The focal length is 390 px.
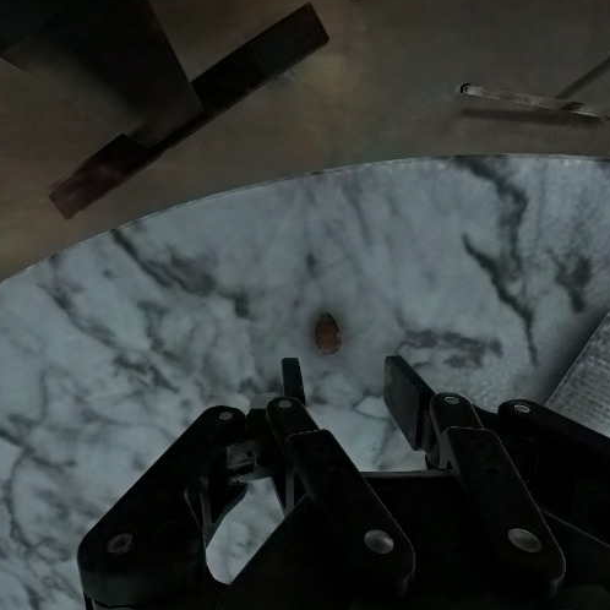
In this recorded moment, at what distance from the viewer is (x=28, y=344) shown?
0.183 m

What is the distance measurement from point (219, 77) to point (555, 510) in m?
0.803

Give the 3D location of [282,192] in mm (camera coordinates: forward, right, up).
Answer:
(179, -12, 51)

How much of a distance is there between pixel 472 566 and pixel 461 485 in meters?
0.018

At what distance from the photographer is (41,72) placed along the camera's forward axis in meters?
0.341

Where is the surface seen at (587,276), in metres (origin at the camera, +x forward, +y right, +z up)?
(0.205, 0.133, 0.014)

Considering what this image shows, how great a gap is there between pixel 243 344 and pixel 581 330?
0.556ft

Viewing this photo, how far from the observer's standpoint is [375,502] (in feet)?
0.254

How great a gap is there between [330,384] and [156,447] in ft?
0.331

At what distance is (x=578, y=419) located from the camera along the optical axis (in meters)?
0.194

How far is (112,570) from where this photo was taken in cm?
6.5

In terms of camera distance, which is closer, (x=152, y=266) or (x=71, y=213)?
(x=152, y=266)

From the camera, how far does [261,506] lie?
221 mm

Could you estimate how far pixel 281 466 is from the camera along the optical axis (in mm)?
120

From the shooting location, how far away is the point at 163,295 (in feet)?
0.606

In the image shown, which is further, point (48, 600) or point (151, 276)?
point (48, 600)

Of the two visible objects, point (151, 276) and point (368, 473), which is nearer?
point (368, 473)
